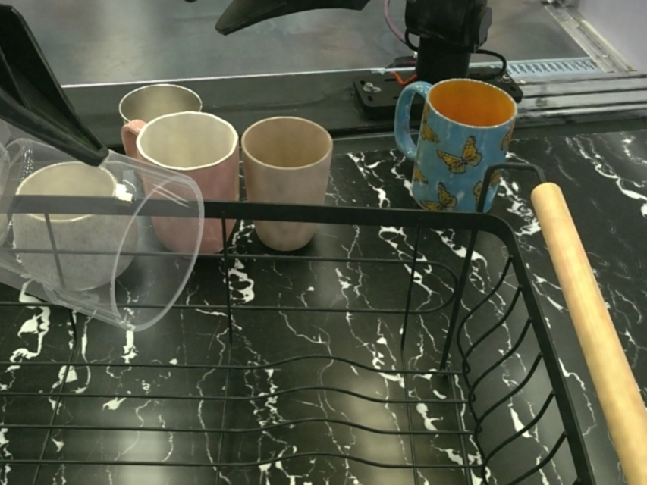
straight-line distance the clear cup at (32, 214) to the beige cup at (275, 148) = 39 cm.
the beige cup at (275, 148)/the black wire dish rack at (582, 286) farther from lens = The beige cup.
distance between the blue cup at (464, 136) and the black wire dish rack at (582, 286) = 30 cm.
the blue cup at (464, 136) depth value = 65 cm.
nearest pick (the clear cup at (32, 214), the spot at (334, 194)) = The clear cup at (32, 214).
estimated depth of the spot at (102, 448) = 52 cm.
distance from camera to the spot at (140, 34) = 97 cm.
